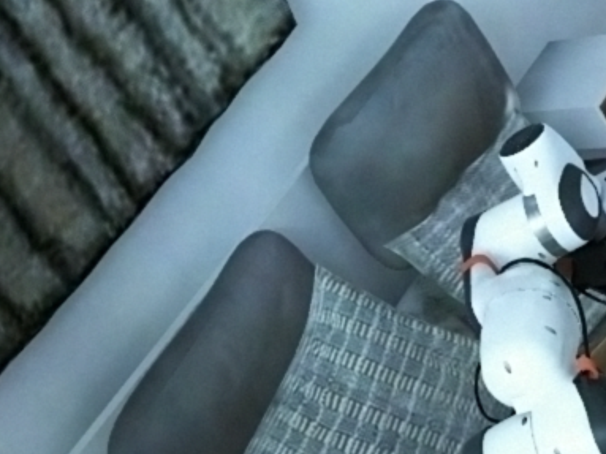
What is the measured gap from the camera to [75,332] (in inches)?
120.35

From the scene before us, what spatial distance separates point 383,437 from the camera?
9.306ft

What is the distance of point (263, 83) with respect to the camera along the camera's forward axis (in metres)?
3.373

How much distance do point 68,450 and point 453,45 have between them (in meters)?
1.230

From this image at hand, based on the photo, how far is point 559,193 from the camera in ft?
6.171

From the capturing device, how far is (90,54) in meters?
3.028

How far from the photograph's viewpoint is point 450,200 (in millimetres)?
3286

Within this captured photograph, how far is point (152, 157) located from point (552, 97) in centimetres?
115.9

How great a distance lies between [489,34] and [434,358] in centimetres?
124.4

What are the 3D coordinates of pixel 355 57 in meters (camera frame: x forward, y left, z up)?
(3.554, -0.122, 0.397)

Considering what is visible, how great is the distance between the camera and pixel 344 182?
3256 mm

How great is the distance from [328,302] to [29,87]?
0.704 metres

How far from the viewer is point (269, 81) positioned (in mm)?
3385

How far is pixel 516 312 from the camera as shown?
1.649m

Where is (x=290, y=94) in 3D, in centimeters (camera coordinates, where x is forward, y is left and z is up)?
(342.4, 2.8, 29.9)

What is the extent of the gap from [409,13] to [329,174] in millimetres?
619

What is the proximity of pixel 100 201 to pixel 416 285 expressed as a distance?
31.69 inches

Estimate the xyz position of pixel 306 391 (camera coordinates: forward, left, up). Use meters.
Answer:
(2.862, -0.006, -0.308)
